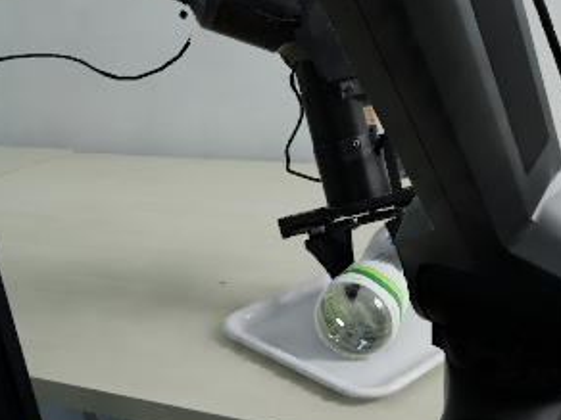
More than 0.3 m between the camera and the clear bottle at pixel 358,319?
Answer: Yes
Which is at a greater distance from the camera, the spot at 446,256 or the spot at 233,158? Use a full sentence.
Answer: Of the spot at 446,256 and the spot at 233,158, the camera is farther from the spot at 233,158.
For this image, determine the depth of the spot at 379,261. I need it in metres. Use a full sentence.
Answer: In this image, the depth of the spot at 379,261 is roughly 0.568 m.
